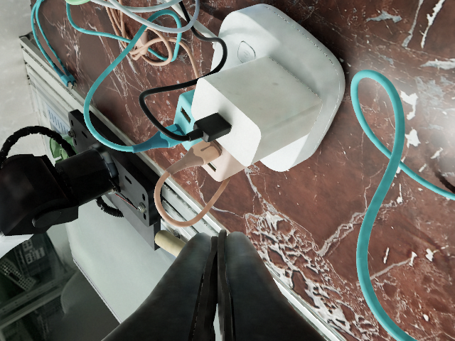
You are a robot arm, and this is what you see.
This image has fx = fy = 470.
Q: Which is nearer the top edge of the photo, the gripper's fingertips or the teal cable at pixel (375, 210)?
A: the teal cable at pixel (375, 210)
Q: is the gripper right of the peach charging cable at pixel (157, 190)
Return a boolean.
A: true
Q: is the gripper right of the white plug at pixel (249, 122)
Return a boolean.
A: false
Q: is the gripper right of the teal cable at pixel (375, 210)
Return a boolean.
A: false
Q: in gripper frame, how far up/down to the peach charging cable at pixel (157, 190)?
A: 0.083 m down
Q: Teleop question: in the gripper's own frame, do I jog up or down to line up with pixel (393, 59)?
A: down
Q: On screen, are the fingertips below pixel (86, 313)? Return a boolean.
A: false
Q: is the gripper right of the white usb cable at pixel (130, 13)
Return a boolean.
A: true
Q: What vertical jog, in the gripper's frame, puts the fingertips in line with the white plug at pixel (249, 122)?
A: 0.038 m down
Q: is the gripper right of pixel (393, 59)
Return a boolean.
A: false
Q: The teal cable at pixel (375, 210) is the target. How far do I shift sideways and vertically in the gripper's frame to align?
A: 0.051 m right / 0.023 m down
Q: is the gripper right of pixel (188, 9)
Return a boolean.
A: true
